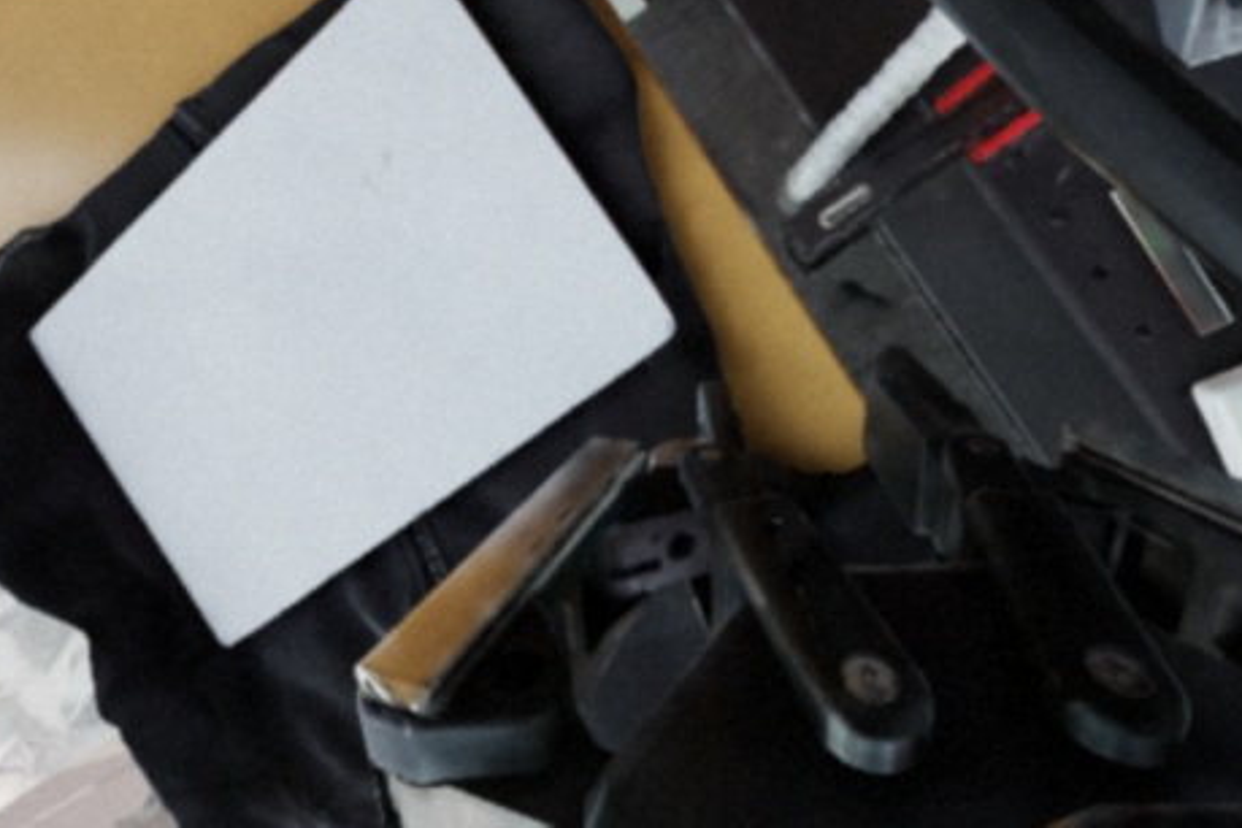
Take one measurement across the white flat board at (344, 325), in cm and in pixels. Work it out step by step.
Physical size ~ 19.9 cm
Edge pixels: (215, 141), (457, 486)
Size in the image = sqrt((457 - 215)**2 + (486 - 141)**2) = 421 px
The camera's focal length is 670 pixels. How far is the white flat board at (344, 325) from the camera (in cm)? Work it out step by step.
Distance = focal length * physical size / size in the image = 670 * 19.9 / 421 = 31.7 cm
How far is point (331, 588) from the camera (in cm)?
33.7
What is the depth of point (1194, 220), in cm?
2.2
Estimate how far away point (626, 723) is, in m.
0.295
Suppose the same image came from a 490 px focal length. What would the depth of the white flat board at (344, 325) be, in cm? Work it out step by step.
Distance = focal length * physical size / size in the image = 490 * 19.9 / 421 = 23.2 cm
